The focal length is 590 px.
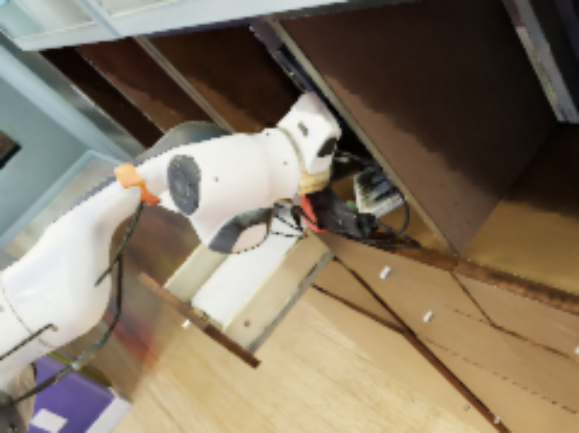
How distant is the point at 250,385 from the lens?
2.631m

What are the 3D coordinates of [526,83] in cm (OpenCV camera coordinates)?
(28.7, -16.0, 68.4)

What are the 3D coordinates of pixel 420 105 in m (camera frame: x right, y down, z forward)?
(0.141, -0.114, 0.617)

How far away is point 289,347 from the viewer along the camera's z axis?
263.2cm

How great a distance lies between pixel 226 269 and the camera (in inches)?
50.79

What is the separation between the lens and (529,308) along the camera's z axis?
605 mm

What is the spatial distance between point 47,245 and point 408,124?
0.460 metres

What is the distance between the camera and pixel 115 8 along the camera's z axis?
779mm

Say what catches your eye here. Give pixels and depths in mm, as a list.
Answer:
- book [546,25]: 631 mm

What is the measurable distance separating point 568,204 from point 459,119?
0.506 ft

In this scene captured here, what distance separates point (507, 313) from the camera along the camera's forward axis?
0.669 meters

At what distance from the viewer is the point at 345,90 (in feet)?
1.884

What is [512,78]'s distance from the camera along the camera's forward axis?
0.672m
